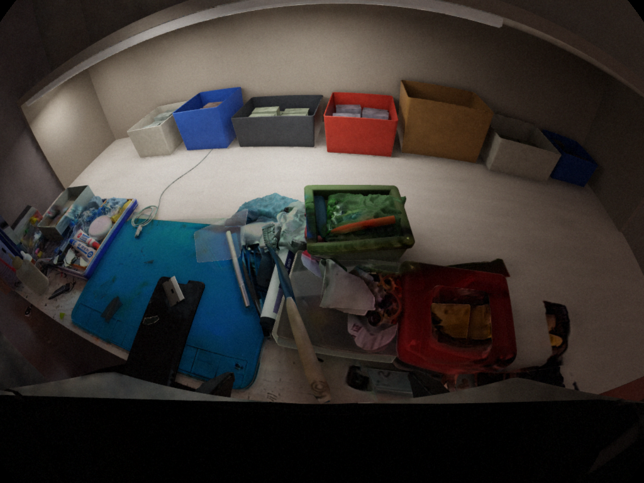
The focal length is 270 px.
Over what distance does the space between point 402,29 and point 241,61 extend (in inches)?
12.89

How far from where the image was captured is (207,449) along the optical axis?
0.044ft

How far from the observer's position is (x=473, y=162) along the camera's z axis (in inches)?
17.32

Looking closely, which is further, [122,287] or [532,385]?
[122,287]

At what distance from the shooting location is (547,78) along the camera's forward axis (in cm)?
35.0

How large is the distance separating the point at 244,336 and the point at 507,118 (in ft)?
2.072

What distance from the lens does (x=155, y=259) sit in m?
0.317

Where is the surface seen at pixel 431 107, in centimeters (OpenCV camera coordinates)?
(17.8, -21.9, 37.7)

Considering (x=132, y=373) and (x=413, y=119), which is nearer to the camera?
(x=132, y=373)

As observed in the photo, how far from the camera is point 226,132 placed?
1.565 feet

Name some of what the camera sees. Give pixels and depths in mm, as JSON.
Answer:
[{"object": "red plastic case", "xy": [470, 309], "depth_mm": 207}, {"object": "blue repair mat", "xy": [214, 339], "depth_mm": 247}, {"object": "parts bin", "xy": [452, 133], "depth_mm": 404}, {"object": "green bin", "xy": [373, 209], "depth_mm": 273}]

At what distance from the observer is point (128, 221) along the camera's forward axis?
370 millimetres

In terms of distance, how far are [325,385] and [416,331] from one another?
0.089 metres

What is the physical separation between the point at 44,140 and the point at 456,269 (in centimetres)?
88.5

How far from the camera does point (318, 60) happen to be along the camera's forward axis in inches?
17.58

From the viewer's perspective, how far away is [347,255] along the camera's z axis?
0.262 m

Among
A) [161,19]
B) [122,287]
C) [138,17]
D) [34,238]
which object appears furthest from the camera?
[138,17]

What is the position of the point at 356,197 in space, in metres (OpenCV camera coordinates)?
(0.038, -0.049, 0.292)
